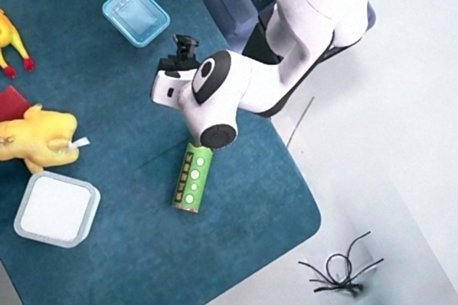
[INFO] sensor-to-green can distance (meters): 1.4
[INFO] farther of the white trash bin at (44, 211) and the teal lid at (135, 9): teal lid
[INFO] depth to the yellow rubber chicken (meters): 1.4
